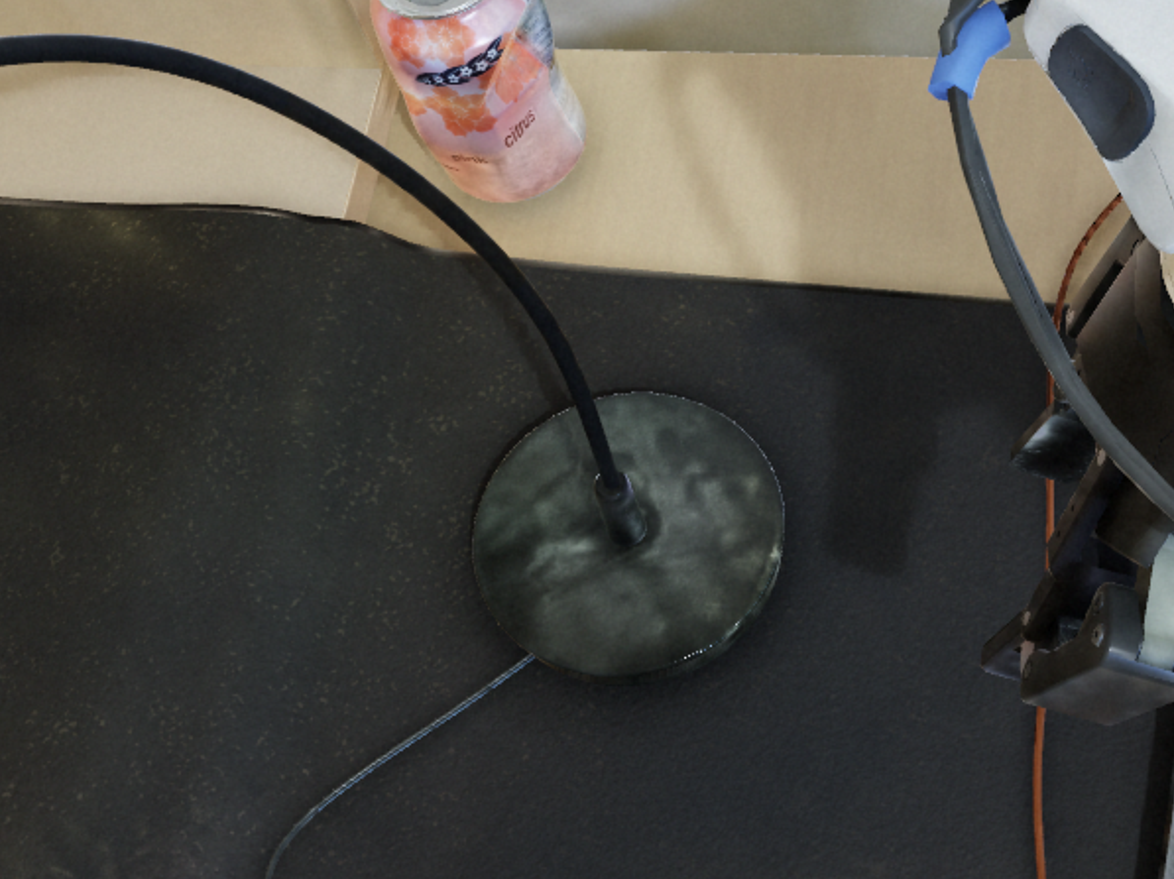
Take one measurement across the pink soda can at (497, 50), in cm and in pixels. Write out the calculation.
Physical size ~ 6.7 cm
Opposite edges: (399, 85), (552, 32)
Size in pixels = sqrt((552 - 399)**2 + (85 - 32)**2) = 162 px
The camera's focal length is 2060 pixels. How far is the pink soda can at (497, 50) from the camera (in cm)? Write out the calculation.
Depth = focal length * physical size / size in pixels = 2060 * 6.7 / 162 = 85.2 cm
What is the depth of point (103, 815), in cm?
75.5
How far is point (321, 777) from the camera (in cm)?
77.9
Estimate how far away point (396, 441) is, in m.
0.843
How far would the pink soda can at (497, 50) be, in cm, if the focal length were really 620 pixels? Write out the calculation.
Depth = focal length * physical size / size in pixels = 620 * 6.7 / 162 = 25.6 cm
